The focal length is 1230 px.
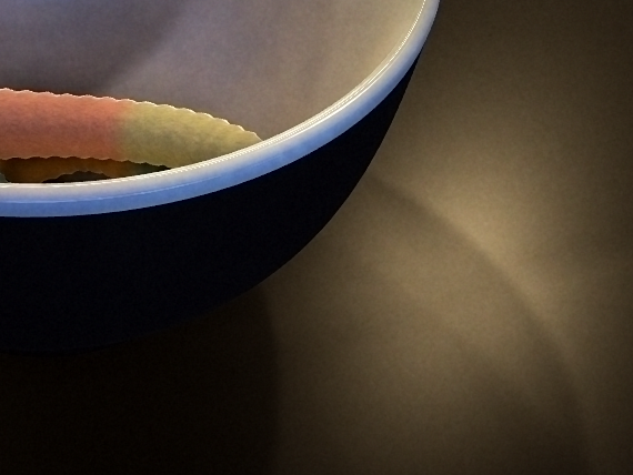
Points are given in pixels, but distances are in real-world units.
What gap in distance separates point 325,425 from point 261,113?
0.054m

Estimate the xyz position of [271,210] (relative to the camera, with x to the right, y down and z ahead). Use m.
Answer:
(-0.005, -0.003, 0.149)

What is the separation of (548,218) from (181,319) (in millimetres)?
93

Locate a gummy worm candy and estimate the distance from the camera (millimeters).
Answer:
(152, 125), 187 millimeters

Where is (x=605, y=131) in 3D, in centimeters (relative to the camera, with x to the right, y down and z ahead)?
(5.8, -2.1, 25.1)

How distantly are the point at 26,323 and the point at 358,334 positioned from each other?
7.2cm

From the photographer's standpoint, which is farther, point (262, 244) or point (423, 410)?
point (423, 410)

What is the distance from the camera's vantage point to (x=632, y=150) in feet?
0.814

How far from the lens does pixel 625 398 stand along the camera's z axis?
0.206 metres

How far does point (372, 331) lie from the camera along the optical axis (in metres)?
0.209

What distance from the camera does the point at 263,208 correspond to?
14.7cm

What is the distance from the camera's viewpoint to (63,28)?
225 mm

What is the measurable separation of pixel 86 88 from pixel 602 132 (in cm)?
10.3

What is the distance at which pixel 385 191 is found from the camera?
231 millimetres

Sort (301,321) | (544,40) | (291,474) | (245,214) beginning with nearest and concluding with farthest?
(245,214) → (291,474) → (301,321) → (544,40)

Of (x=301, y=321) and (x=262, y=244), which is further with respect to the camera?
(x=301, y=321)

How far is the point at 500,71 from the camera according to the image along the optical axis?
260 mm

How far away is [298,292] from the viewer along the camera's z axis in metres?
0.212
